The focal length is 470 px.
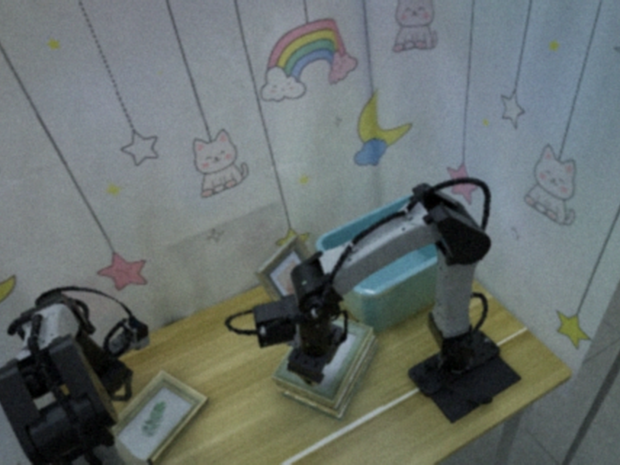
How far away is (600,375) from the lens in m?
1.70

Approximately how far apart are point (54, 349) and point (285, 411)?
0.52 m

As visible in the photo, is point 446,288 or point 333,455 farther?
point 333,455

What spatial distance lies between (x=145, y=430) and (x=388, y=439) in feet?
1.60

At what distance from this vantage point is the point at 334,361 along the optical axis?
0.98 meters

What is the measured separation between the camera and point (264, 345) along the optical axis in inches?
30.07

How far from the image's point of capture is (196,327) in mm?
1168

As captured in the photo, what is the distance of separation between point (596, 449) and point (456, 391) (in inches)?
37.31

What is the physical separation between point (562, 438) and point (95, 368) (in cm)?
149.0

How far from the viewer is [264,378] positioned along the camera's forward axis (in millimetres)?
1033

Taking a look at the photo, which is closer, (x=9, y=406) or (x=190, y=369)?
(x=9, y=406)

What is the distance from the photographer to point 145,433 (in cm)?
96.4

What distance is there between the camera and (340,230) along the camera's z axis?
3.658 feet

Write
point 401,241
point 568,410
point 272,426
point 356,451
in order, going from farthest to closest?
point 568,410
point 272,426
point 356,451
point 401,241

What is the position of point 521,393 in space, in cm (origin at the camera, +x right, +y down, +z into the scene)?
(42.6, 32.3, 92.6)

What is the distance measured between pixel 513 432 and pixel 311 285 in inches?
28.18

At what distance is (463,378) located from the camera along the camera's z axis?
0.96m

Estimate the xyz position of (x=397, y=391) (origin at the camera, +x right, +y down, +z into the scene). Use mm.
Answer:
(181, 329, 966)

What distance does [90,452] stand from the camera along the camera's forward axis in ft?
1.80

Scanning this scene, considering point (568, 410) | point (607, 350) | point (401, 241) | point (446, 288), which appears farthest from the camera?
point (607, 350)

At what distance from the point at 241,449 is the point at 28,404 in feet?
1.55

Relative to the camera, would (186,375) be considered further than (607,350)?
No

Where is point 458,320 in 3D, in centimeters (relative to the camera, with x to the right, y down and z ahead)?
(27.0, 16.1, 84.8)
